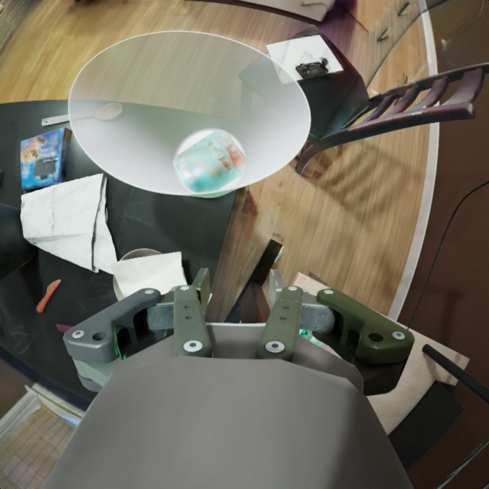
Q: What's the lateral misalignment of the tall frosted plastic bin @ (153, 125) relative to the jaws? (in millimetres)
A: Left 155 mm
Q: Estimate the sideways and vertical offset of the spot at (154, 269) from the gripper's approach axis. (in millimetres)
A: Left 188 mm; down 91 mm
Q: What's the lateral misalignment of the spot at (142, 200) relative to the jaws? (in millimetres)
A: Left 232 mm
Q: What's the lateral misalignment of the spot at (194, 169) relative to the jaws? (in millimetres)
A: Left 100 mm
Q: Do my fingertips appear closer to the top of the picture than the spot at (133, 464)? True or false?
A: True
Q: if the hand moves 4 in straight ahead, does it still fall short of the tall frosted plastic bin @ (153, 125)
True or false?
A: True
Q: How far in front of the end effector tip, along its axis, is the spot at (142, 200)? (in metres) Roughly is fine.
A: 0.36 m
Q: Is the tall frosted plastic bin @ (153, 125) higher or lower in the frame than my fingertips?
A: Higher
